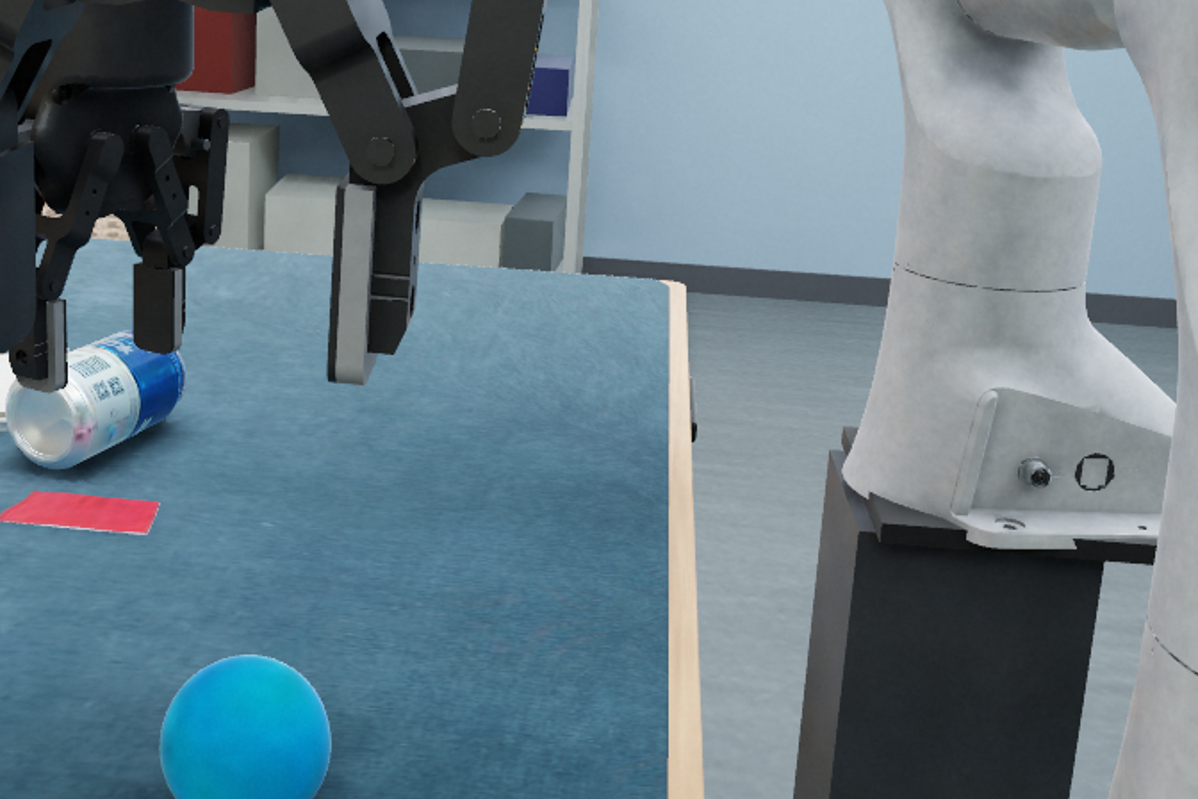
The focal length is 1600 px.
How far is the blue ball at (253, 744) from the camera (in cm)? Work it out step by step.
True span ≈ 6.4 cm
Opposite edges: (160, 744), (331, 744)
Span in pixels = 331 - 160 = 171 px
Depth = focal length × true span / span in pixels = 1600 × 6.4 / 171 = 59.9 cm
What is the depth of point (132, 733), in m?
0.68
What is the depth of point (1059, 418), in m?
0.91
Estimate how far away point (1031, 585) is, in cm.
93.0
